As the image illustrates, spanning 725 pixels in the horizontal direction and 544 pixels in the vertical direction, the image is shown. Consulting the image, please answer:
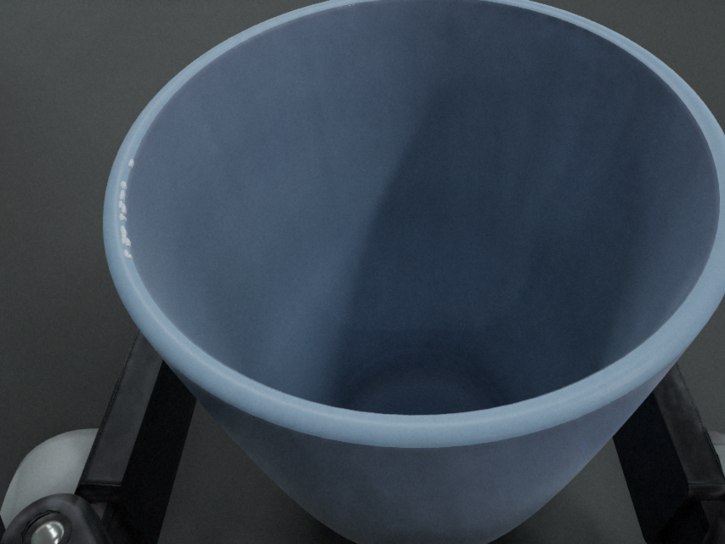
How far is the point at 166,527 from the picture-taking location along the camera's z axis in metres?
0.153

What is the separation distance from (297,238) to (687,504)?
0.279ft

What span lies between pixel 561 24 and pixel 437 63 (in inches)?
0.90

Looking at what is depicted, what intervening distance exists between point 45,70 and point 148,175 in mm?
247

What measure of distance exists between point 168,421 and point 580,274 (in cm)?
8.2

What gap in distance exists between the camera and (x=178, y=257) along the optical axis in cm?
8.8

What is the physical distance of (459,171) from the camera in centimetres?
12.2

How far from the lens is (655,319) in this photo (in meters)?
0.077

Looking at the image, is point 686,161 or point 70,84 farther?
point 70,84

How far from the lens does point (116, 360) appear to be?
184 millimetres

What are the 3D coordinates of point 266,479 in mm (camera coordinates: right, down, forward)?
(-25, 55, 158)

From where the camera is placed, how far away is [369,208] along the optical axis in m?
0.131

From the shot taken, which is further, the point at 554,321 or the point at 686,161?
the point at 554,321

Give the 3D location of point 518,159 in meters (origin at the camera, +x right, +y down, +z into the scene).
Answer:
(0.030, -0.022, 0.112)

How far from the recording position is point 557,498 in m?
0.149

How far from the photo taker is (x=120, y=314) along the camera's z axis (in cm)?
19.5

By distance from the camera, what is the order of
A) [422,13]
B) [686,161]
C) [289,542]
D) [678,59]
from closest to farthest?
1. [686,161]
2. [422,13]
3. [289,542]
4. [678,59]
